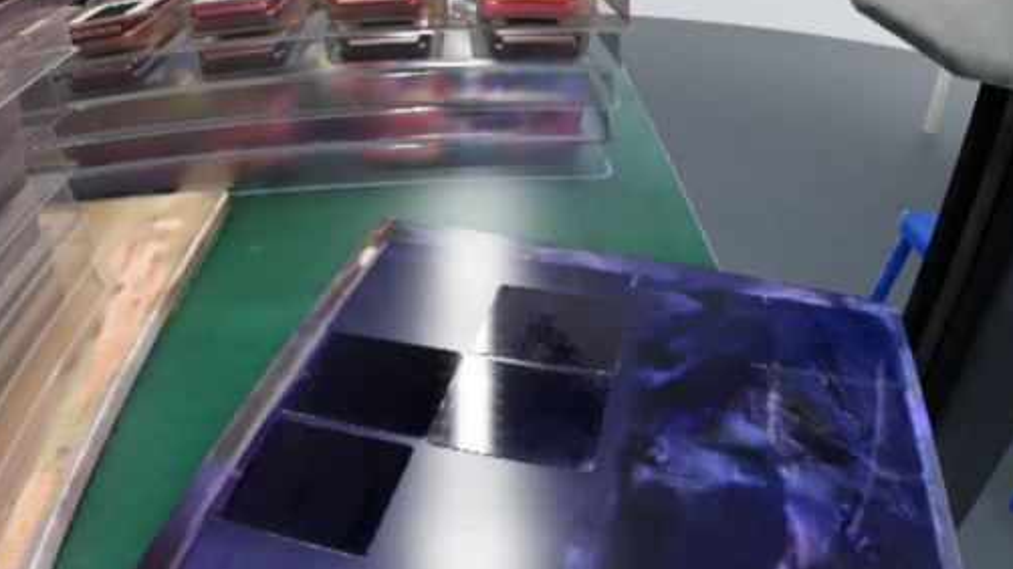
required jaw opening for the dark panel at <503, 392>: 5.8 centimeters
